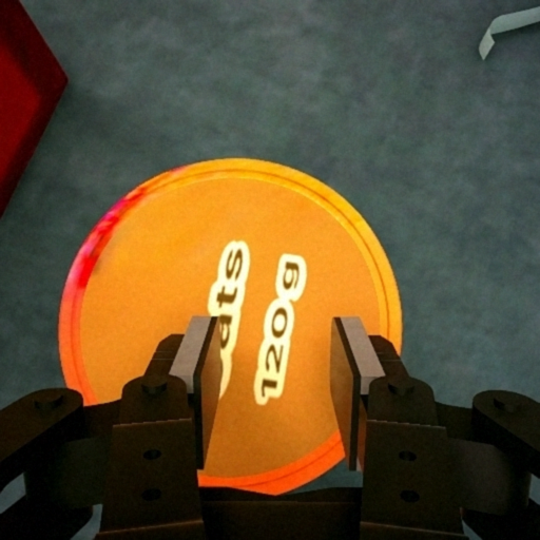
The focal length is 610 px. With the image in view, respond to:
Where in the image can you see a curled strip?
[510,18]

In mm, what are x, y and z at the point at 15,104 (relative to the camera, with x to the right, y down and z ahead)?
(-123, -80, 297)

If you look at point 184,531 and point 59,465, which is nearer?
point 184,531

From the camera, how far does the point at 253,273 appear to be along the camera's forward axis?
19.0 centimetres

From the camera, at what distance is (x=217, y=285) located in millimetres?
189

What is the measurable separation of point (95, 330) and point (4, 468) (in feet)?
0.31

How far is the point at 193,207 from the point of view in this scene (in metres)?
0.20

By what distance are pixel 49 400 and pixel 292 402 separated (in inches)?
3.44

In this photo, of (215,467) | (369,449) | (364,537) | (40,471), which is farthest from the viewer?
(215,467)

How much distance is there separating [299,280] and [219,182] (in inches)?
1.60

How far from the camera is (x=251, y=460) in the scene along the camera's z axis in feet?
0.58

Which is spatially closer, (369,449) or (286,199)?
(369,449)

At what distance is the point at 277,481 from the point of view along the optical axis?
0.18 meters

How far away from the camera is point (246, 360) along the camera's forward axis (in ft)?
0.60

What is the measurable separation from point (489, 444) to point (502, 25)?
30.0 centimetres

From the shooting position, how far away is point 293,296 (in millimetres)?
188

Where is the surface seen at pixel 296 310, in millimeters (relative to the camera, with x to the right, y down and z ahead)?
(8, 12, 187)

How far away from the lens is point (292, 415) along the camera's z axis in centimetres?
18.1
